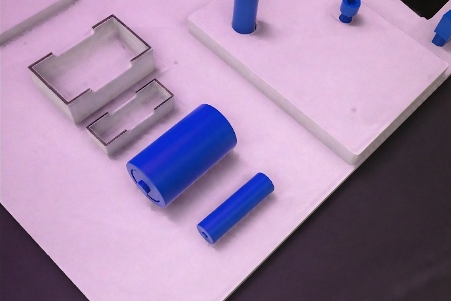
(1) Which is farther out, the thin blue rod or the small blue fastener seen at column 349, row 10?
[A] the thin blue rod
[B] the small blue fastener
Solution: [B] the small blue fastener
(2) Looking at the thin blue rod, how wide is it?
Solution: 1.4 cm.
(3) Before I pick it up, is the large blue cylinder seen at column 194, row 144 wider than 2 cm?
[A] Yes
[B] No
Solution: [A] Yes
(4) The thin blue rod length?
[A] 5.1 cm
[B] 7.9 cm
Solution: [A] 5.1 cm
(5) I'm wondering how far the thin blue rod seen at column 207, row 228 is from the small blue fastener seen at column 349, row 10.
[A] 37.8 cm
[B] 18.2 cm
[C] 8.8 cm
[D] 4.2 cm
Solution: [B] 18.2 cm
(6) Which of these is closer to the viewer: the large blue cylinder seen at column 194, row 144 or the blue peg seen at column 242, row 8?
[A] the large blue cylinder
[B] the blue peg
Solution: [A] the large blue cylinder
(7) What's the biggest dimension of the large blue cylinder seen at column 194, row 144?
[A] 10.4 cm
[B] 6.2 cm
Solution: [B] 6.2 cm
